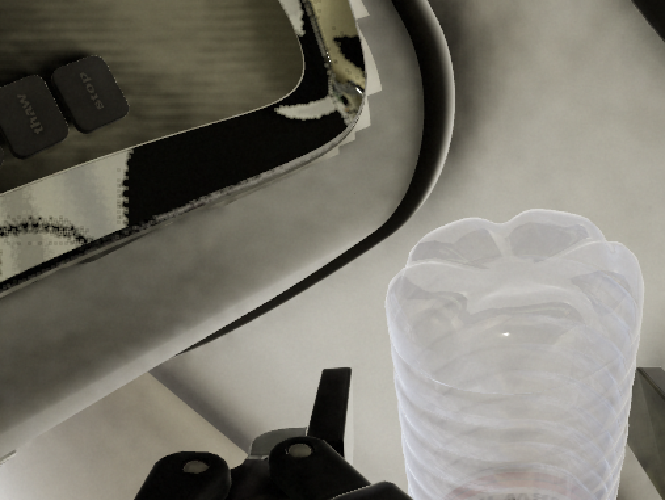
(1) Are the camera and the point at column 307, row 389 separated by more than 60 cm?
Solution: No
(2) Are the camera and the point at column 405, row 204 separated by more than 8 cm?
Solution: Yes
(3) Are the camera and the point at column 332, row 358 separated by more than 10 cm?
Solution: Yes
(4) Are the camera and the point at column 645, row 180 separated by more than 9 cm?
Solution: Yes
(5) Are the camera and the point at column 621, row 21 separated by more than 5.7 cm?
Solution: Yes
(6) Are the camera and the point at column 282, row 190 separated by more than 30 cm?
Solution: No
